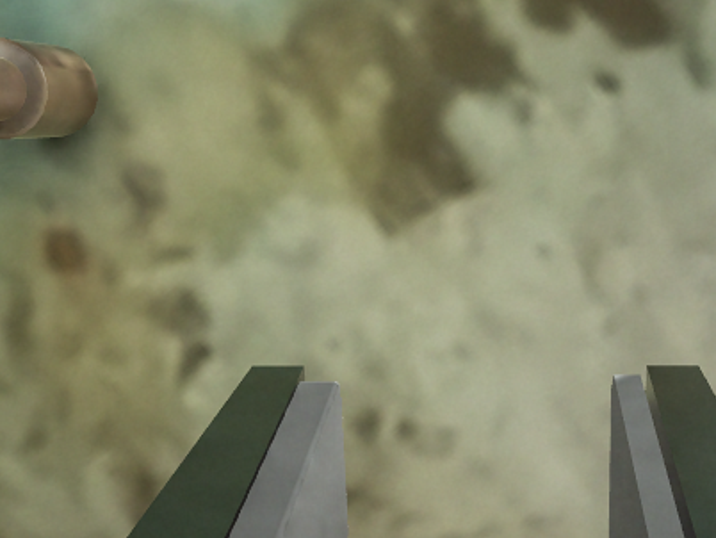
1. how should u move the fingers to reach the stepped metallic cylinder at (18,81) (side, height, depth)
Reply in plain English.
Looks like 2.5 inches to the left, 0.8 inches up and 2.7 inches forward.
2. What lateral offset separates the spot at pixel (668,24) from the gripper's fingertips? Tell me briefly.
1.0 inches to the right or so.
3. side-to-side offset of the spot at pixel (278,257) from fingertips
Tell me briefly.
From here, 1.3 inches to the left.
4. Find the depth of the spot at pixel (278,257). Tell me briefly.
About 6.5 inches from the camera.
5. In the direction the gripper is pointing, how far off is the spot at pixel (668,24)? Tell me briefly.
About 3.4 inches.
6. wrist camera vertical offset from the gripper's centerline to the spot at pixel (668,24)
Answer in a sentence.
The spot at pixel (668,24) is 1.0 inches up.
